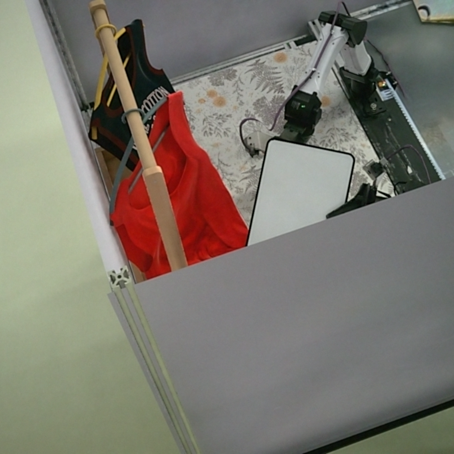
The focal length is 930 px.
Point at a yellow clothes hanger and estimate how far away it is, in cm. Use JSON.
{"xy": [101, 80], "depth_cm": 217.8}
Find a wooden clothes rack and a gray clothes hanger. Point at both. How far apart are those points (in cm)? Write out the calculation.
Wooden clothes rack: pixel (156, 192), depth ≈ 194.3 cm
Gray clothes hanger: pixel (129, 145), depth ≈ 203.0 cm
Offset across the image ≈ 12.5 cm
Depth offset = 203.0 - 194.3 = 8.7 cm
Total distance = √(offset across the image² + depth offset²) = √(12.5² + 8.7²) = 15.2 cm
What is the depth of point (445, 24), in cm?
279.4
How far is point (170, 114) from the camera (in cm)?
215.9
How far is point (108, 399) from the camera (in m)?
3.097
